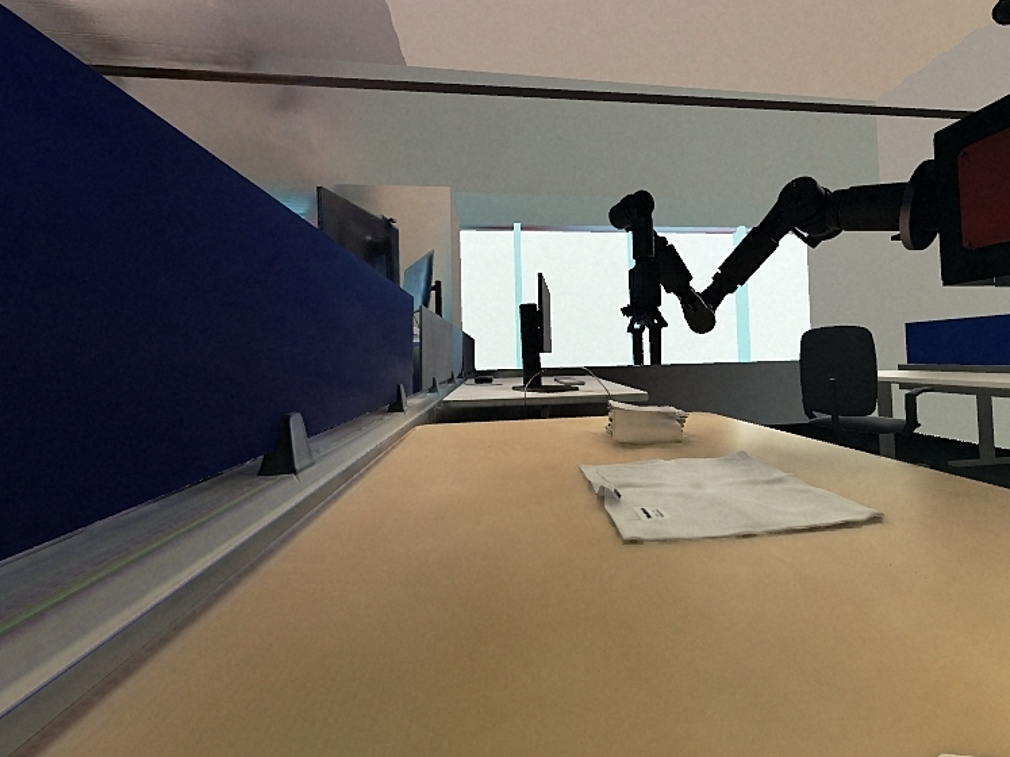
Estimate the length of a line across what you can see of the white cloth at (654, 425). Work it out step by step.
Real span ~ 15.2 cm
Opposite edges: (612, 420), (681, 429)
Span in pixels = sqrt((681 - 612)**2 + (429 - 420)**2) = 70 px
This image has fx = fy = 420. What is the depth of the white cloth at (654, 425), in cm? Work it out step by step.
Depth = focal length * real span / span in pixels = 420 * 15.2 / 70 = 91.2 cm
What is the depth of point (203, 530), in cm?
35.3
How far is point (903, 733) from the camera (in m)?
0.211
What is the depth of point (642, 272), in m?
0.882
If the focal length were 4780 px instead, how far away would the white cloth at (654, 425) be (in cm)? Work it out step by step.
Depth = focal length * real span / span in pixels = 4780 * 15.2 / 70 = 1037.9 cm
